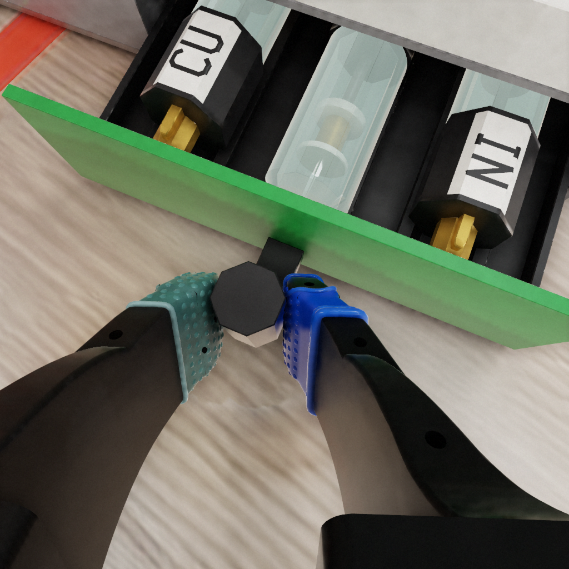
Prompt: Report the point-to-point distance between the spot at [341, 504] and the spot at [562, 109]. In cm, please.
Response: 15.8

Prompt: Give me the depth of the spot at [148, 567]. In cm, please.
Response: 12.8

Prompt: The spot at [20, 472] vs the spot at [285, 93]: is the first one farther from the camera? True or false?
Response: false

